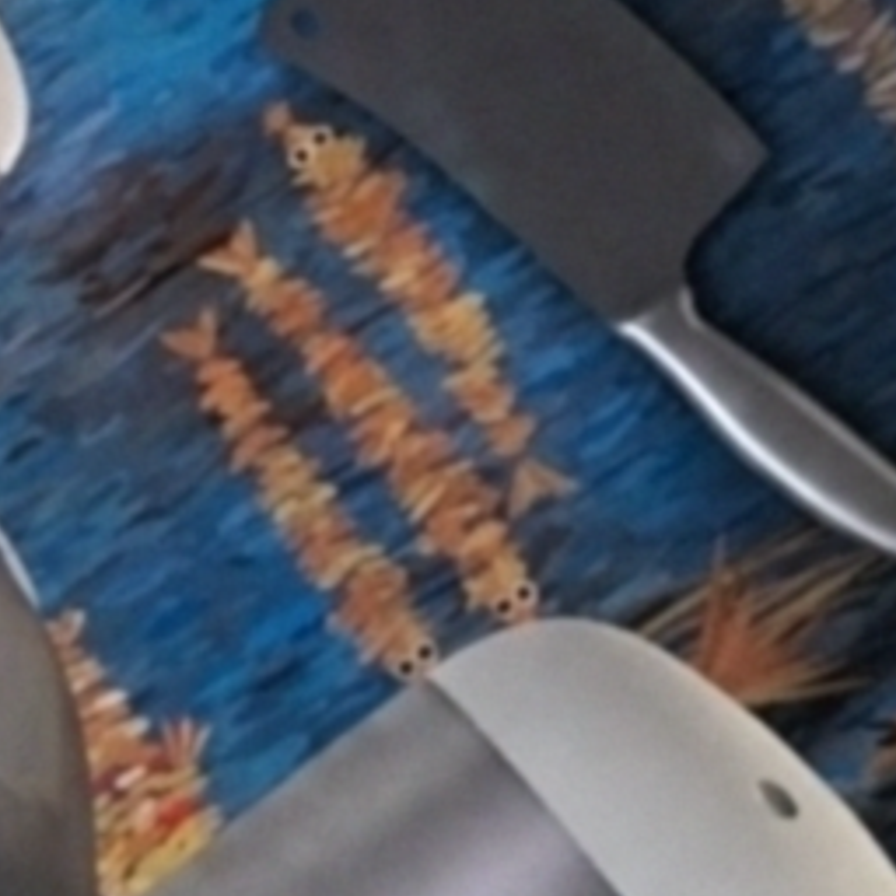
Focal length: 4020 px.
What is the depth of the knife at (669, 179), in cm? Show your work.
True size ≈ 7.9 cm
Edges: (574, 290), (730, 109)
Size in the image = sqrt((730 - 574)^2 + (290 - 109)^2) = 239 px
Depth = focal length * true size / size in the image = 4020 * 7.9 / 239 = 132.9 cm
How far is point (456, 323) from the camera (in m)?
1.313
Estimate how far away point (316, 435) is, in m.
1.307
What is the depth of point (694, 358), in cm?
129.1
